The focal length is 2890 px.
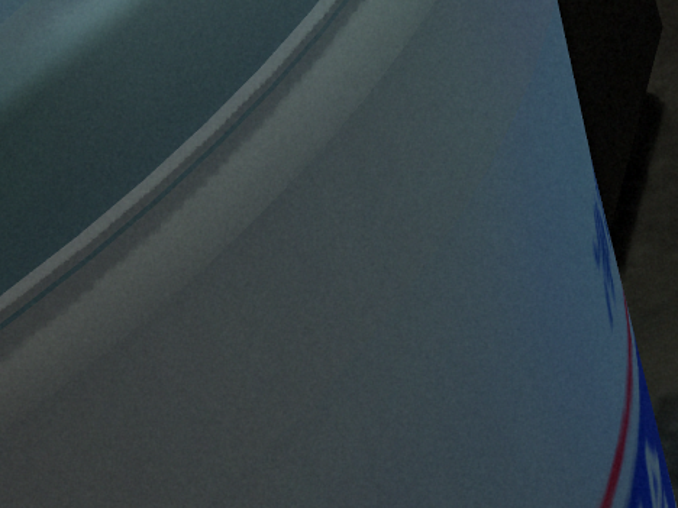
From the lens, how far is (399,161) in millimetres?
327

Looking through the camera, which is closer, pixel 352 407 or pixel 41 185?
pixel 41 185

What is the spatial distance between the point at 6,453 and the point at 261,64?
49 mm

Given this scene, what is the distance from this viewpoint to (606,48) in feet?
2.480

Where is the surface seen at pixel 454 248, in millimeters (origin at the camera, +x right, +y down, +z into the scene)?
(14, -1, 350)

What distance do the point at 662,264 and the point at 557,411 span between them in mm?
391

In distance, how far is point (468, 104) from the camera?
0.339 m

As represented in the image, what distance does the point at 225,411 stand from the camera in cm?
31.2

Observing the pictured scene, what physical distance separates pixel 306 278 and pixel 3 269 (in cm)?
4.2

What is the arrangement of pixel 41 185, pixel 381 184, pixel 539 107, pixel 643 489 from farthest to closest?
1. pixel 643 489
2. pixel 539 107
3. pixel 381 184
4. pixel 41 185

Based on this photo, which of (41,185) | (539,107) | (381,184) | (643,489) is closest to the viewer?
(41,185)

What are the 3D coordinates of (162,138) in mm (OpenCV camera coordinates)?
(-18, -12, 297)

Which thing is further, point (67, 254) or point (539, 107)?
point (539, 107)

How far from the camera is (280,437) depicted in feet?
1.072

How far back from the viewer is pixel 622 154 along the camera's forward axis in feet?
2.504

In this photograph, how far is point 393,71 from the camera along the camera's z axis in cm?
32.4

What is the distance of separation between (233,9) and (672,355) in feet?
1.496

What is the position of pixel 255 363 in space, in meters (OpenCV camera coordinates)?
(-0.009, 0.012, 0.313)

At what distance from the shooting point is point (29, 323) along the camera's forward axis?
29.1cm

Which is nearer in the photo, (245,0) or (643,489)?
(245,0)

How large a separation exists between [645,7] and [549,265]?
422mm

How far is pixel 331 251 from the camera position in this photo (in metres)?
0.319
